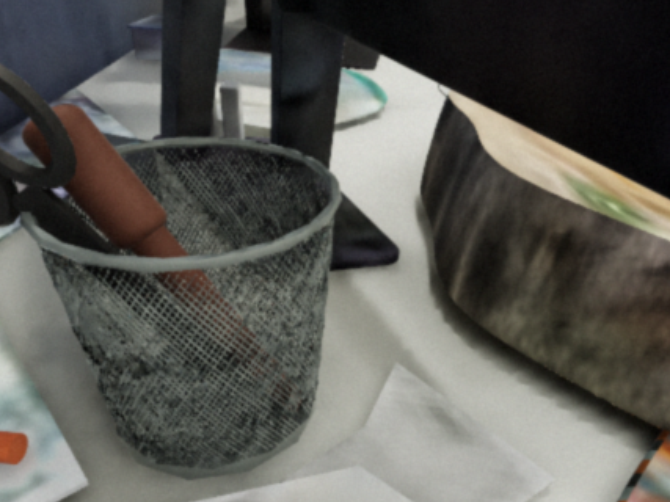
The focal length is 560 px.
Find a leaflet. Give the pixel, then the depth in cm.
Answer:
(407, 457), 17.7 cm

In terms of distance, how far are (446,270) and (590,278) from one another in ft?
0.244

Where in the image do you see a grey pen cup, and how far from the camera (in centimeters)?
(148, 407), 16.0 centimeters

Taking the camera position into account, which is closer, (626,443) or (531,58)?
(531,58)

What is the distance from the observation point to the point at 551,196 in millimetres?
199

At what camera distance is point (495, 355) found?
0.227 metres

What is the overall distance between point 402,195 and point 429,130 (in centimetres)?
14.1

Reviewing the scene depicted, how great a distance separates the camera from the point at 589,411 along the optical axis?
198mm

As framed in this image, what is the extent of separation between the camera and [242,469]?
177mm

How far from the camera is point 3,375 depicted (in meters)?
0.212

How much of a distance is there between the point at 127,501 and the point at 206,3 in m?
0.227

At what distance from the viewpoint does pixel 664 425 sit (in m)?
0.178

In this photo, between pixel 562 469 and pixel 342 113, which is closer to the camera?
pixel 562 469

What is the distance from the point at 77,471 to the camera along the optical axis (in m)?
0.173

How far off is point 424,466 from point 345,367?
0.057 m

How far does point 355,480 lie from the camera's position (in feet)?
0.554

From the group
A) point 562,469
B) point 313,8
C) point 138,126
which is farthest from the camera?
point 138,126

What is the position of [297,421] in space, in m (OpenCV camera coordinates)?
(-0.012, 0.057, 0.185)

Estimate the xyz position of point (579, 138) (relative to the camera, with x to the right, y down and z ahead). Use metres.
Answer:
(0.064, -0.029, 0.140)
